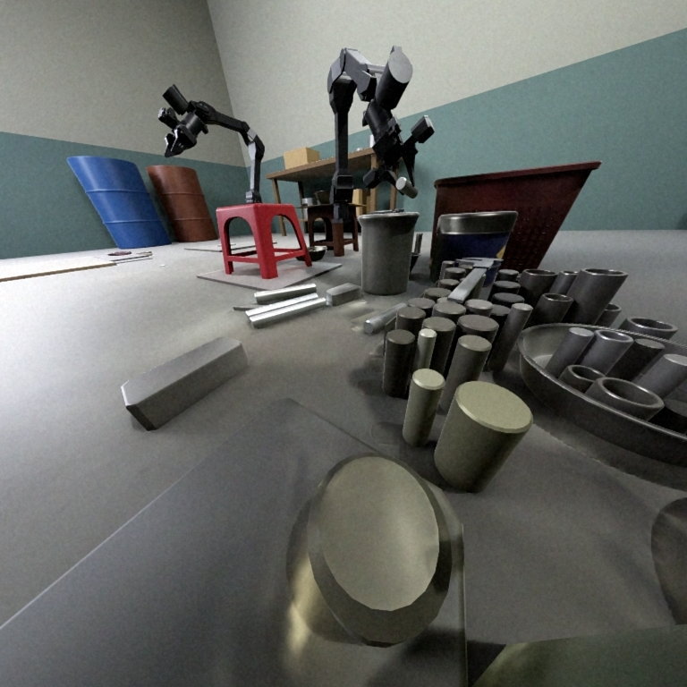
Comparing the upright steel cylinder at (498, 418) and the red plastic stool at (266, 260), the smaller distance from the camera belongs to the upright steel cylinder.
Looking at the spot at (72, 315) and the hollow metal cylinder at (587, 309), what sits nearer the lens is the hollow metal cylinder at (587, 309).
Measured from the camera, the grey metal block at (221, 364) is 30 cm away.
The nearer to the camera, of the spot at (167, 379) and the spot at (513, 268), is the spot at (167, 379).
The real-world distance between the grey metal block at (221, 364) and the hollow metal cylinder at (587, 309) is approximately 55 cm.
